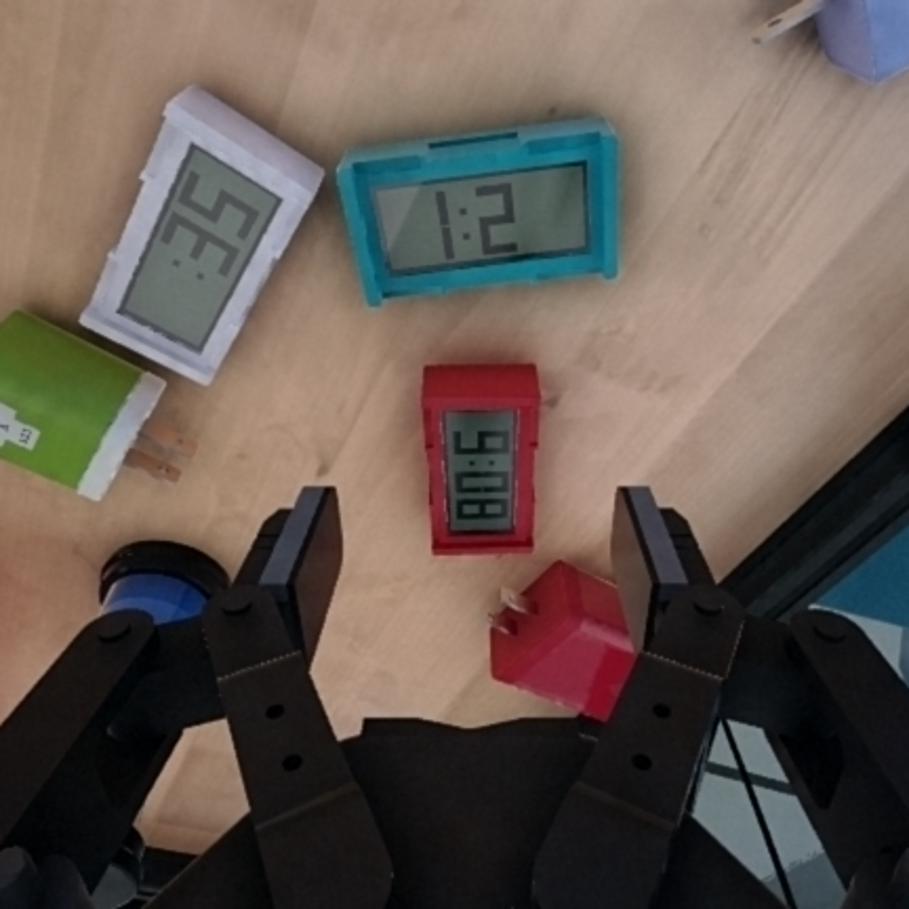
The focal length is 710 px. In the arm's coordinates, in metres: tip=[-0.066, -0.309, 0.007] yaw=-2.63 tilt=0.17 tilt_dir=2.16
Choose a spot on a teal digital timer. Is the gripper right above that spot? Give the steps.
Teal digital timer: pixel (476, 186)
Spot straight below the gripper: (476, 408)
Gap right in the image: about 0.001 m
Gap up in the image: about 0.061 m
Image right, in the arm's axes = (cos(yaw), sin(yaw)) = (cos(-2.63), sin(-2.63)) = (-0.872, -0.490)
Image up, in the arm's axes = (-sin(yaw), cos(yaw)) = (0.490, -0.872)
Move = gap right * image right + gap up * image up = 0.001 * (-0.872, -0.490) + 0.061 * (0.490, -0.872) = (0.029, -0.054) m
Goal = tip + move = (-0.066, -0.309) + (0.029, -0.054) = (-0.037, -0.363) m
Length of the move = sqrt(0.029^2 + (-0.054)^2) = 0.061 m
Lined up (within 0.02 m)? 0.061 >= 0.02, so no
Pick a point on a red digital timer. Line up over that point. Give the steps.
Red digital timer: pixel (466, 485)
Spot straight below the gripper: (476, 408)
Gap right in the image: about -0.004 m
Gap up in the image: about -0.029 m
Image right, in the arm's axes = (cos(yaw), sin(yaw)) = (cos(-2.63), sin(-2.63)) = (-0.872, -0.490)
Image up, in the arm's axes = (-sin(yaw), cos(yaw)) = (0.490, -0.872)
Move = gap right * image right + gap up * image up = -0.004 * (-0.872, -0.490) + (-0.029) * (0.490, -0.872) = (-0.011, 0.027) m
Goal = tip + move = (-0.066, -0.309) + (-0.011, 0.027) = (-0.077, -0.282) m
Length of the move = sqrt((-0.011)^2 + 0.027^2) = 0.029 m
Lined up before moving (within 0.02 m)? 0.029 >= 0.02, so no
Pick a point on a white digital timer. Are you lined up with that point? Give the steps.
White digital timer: pixel (236, 173)
Spot straight below the gripper: (476, 408)
Gap right in the image: about -0.053 m
Gap up in the image: about 0.064 m
Image right, in the arm's axes = (cos(yaw), sin(yaw)) = (cos(-2.63), sin(-2.63)) = (-0.872, -0.490)
Image up, in the arm's axes = (-sin(yaw), cos(yaw)) = (0.490, -0.872)
Move = gap right * image right + gap up * image up = -0.053 * (-0.872, -0.490) + 0.064 * (0.490, -0.872) = (0.078, -0.030) m
Goal = tip + move = (-0.066, -0.309) + (0.078, -0.030) = (0.012, -0.339) m
Length of the move = sqrt(0.078^2 + (-0.030)^2) = 0.084 m
Lined up (within 0.02 m)? 0.084 >= 0.02, so no
